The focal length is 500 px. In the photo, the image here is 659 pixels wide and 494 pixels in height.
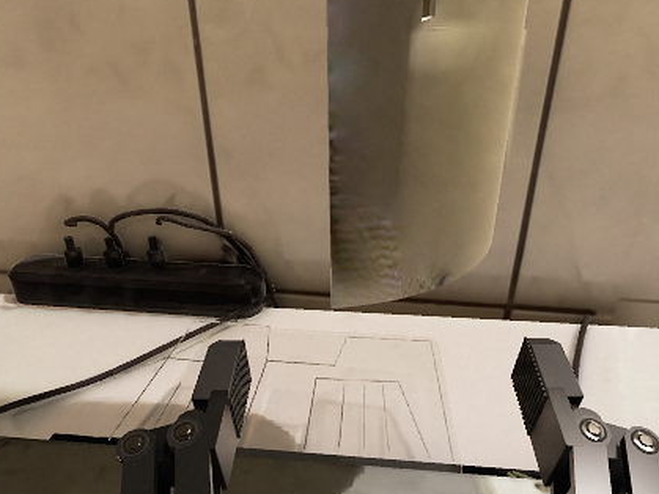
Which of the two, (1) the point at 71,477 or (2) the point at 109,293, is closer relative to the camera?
(1) the point at 71,477

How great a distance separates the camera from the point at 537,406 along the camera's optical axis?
0.114 meters

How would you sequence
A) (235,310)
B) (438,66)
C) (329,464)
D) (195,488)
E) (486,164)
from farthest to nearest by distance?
(235,310), (329,464), (486,164), (438,66), (195,488)

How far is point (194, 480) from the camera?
0.098 m

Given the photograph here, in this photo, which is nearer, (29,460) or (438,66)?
(438,66)

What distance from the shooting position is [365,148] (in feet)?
0.445

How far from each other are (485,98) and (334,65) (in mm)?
53

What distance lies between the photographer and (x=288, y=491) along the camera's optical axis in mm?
236

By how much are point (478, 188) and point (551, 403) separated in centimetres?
7.9

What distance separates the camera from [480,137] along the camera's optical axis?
154 millimetres

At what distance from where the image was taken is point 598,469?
3.75 inches

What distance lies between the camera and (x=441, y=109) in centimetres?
13.9

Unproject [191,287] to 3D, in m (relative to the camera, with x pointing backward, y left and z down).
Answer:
(-0.521, 0.141, 0.041)

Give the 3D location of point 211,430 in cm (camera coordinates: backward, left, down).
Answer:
(-10.7, 2.5, 3.9)

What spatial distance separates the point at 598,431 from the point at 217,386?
0.084 metres

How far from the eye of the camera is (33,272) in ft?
1.807

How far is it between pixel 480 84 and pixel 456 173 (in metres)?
0.027

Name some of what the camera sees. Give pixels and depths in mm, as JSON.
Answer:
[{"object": "black power strip", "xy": [164, 280], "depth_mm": 529}, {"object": "beige cover", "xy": [390, 63], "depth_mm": 124}, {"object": "black cord", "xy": [88, 383], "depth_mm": 443}]
